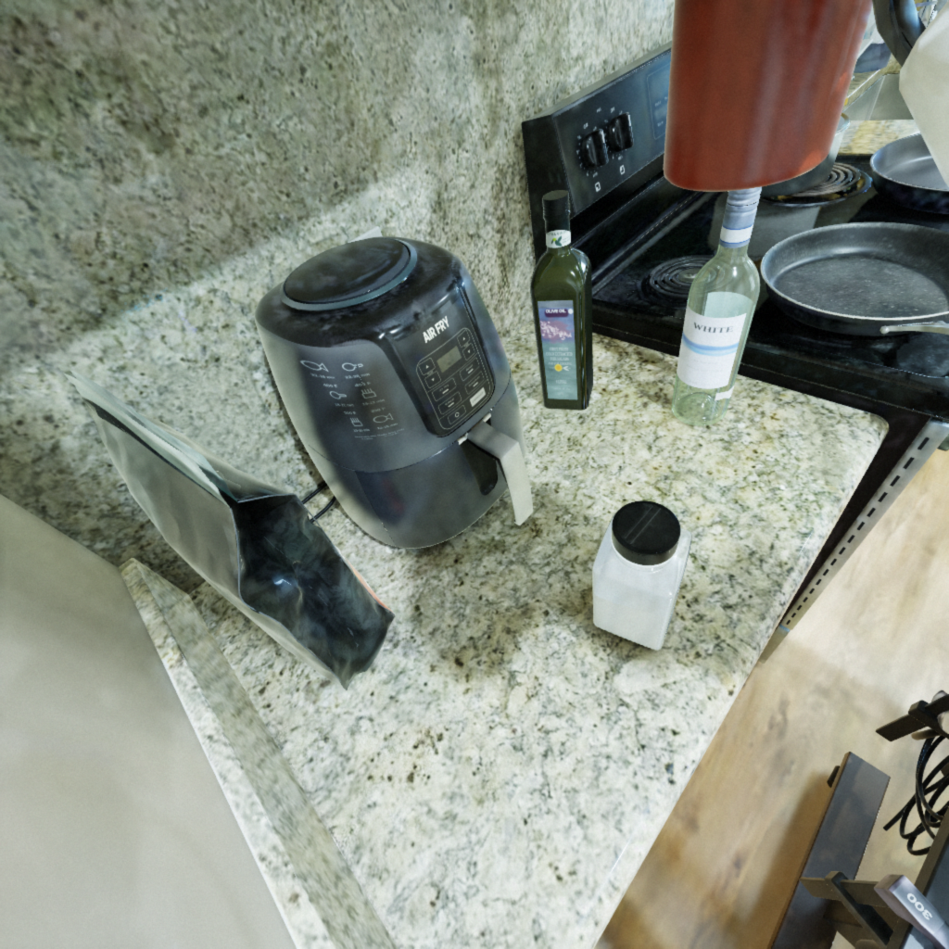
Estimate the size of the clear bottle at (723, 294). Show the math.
True span ≈ 27.7 cm
Endpoints: (688, 423), (748, 205)
Apparent span = √((748 − 688)² + (423 − 205)²) = 226 px
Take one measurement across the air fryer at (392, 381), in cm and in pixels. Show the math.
True span ≈ 25.3 cm
Endpoints: (296, 430), (496, 330)
Apparent span = √((496 − 296)² + (430 − 330)²) = 224 px
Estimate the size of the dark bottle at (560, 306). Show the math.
True span ≈ 28.0 cm
Endpoints: (560, 215), (562, 409)
Apparent span = √((562 − 560)² + (409 − 215)²) = 194 px
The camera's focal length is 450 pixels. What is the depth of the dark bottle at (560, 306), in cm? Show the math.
Distance = focal length × true span / apparent span = 450 × 28.0 / 194 = 64.9 cm
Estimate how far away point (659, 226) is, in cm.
96.3
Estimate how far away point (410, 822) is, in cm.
41.9
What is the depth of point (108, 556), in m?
0.552
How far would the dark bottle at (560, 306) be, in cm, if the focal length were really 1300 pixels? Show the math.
Distance = focal length × true span / apparent span = 1300 × 28.0 / 194 = 187.6 cm
